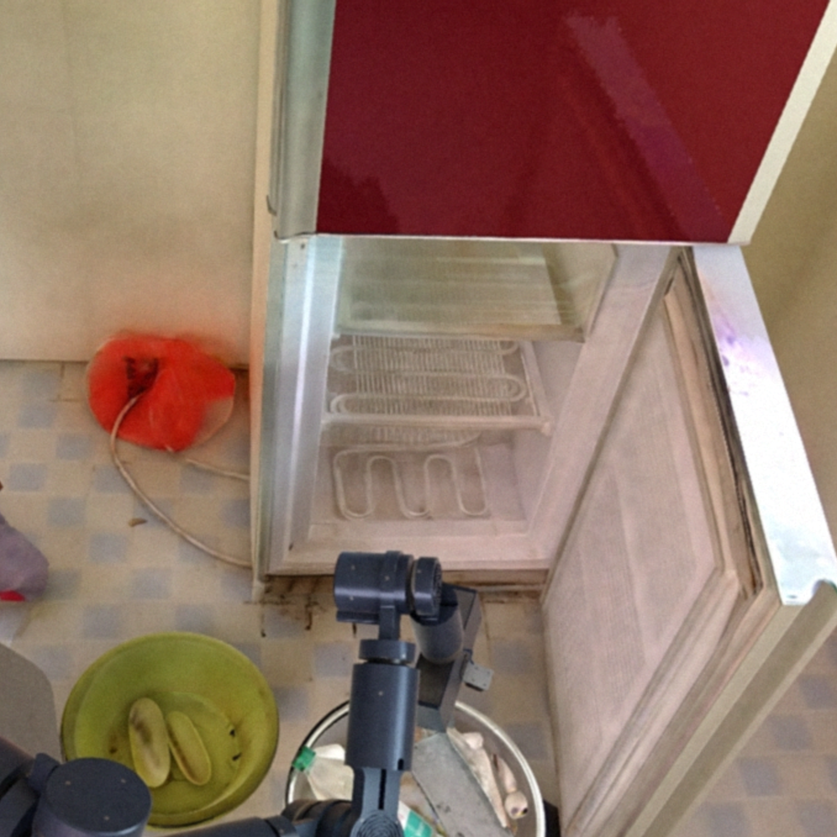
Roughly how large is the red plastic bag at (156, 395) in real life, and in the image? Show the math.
True size: about 27.2 cm
Endpoints: (85, 394), (233, 398)
Apparent size = sqrt((233 - 85)^2 + (398 - 394)^2) = 148 px
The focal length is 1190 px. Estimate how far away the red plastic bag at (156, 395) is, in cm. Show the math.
Distance from the camera = focal length * true size / apparent size = 1190 * 27.2 / 148 = 218.7 cm
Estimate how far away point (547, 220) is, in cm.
132.3
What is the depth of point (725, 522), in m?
1.188
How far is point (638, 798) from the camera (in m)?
1.413
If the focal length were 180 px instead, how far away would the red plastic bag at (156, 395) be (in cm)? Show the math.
Distance from the camera = focal length * true size / apparent size = 180 * 27.2 / 148 = 33.1 cm
